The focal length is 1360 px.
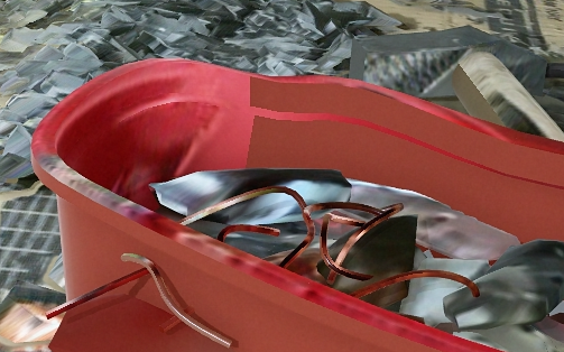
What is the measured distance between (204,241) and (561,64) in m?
0.36

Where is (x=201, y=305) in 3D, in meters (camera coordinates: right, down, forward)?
(-0.018, 0.029, 0.312)

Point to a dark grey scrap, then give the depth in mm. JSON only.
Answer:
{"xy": [545, 285], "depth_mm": 338}

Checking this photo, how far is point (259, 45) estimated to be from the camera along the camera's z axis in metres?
0.64

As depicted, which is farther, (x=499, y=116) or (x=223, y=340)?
(x=499, y=116)

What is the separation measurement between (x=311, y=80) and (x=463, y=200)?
0.188 feet

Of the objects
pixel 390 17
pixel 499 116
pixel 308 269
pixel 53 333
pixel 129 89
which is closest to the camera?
pixel 308 269

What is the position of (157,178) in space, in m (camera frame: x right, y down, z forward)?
(-0.036, 0.001, 0.399)

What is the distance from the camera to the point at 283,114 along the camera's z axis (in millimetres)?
407

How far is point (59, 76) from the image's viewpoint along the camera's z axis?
1.829ft

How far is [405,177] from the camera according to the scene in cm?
40.1

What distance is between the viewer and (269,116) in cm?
40.7

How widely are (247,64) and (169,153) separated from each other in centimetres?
22.9

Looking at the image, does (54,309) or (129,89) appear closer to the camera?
(54,309)

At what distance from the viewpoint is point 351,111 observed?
400 millimetres

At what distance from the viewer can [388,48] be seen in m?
0.61

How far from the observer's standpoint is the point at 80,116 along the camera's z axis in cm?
36.7

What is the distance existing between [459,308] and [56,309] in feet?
0.31
